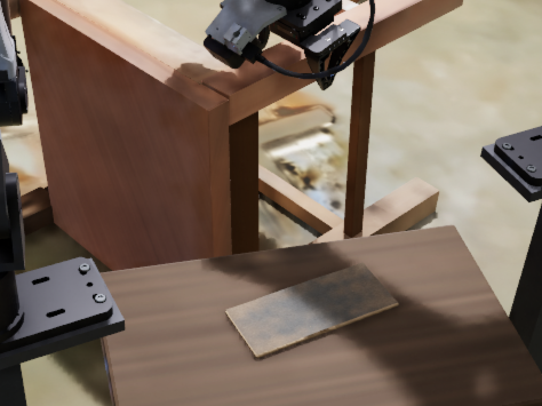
If I drew a straight line from point (135, 308) to the grey rectangular sheet seen at (291, 310), how long would it be? 0.145 metres or so.
What's the distance to point (526, 151) from the camera position? That's 1.018 metres.
Distance from point (266, 398) to point (204, 376)? About 0.059 metres, straight-line.
What's farther from the viewpoint: point (38, 5) or point (266, 398)? Point (38, 5) is further.
Estimate the camera's range to point (204, 376). Roughly 0.903 metres.
Let me know how far beyond point (135, 308) point (406, 4) sits along the viewing direction. That's about 0.265 metres.
What depth would a depth sensor at the camera report for the grey rectangular sheet seen at (291, 310)? Looks like 0.965 metres.
